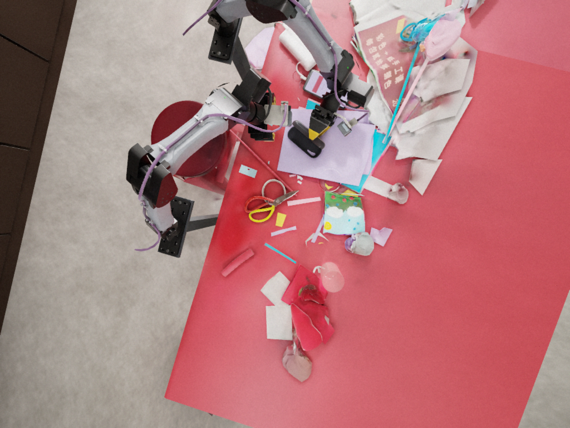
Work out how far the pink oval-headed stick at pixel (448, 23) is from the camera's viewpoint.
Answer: 80.5 cm
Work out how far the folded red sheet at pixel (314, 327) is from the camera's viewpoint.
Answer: 94.4 cm
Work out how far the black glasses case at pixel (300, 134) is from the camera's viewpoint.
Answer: 93.8 cm
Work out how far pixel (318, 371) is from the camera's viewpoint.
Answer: 97.3 cm
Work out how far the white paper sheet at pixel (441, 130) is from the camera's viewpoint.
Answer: 90.4 cm
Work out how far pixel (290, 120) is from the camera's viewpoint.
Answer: 77.3 cm
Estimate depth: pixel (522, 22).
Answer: 88.9 cm
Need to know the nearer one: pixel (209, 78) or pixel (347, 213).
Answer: pixel (347, 213)
